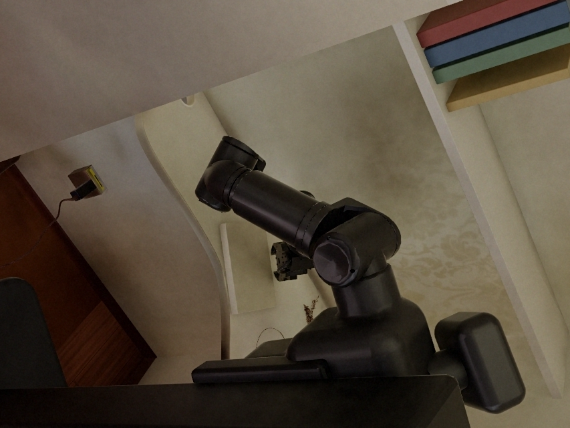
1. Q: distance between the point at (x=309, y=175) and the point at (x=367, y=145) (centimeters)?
About 18.4 cm apart.
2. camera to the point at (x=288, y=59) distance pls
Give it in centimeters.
I'd estimate 115.7 cm.
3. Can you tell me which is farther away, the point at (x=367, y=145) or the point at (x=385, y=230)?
The point at (x=367, y=145) is farther.
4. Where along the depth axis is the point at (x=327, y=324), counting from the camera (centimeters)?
Close to 99.8 cm.
